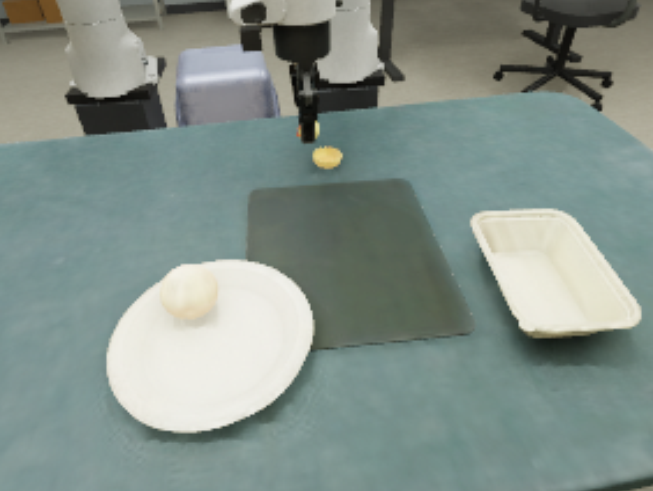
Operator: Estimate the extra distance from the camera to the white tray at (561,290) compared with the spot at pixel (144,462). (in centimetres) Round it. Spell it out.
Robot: Fourteen centimetres
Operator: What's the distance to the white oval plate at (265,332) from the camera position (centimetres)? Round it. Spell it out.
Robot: Forty-nine centimetres
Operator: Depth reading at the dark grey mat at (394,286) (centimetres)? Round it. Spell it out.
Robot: Fifty-four centimetres
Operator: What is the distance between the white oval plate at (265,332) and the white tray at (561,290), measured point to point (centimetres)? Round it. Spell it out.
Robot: Thirty-four centimetres
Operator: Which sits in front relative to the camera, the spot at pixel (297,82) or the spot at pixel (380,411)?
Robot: The spot at pixel (380,411)
